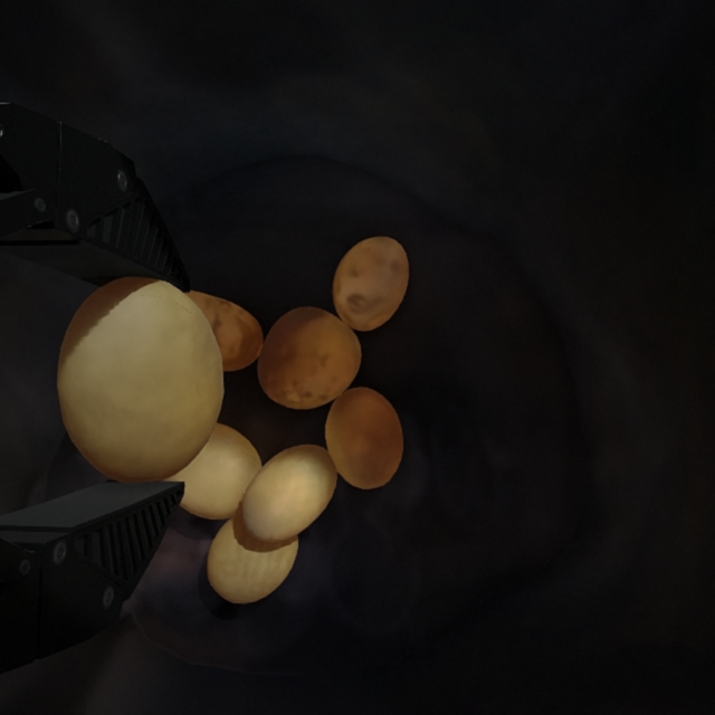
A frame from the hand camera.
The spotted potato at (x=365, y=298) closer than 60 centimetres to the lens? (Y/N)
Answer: Y
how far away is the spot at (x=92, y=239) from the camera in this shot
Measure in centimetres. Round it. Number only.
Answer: 14
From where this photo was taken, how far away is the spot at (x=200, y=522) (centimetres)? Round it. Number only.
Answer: 32
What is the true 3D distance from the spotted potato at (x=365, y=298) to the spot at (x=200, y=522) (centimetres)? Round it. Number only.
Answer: 16
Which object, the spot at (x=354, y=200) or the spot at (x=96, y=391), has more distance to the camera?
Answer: spot at (x=354, y=200)
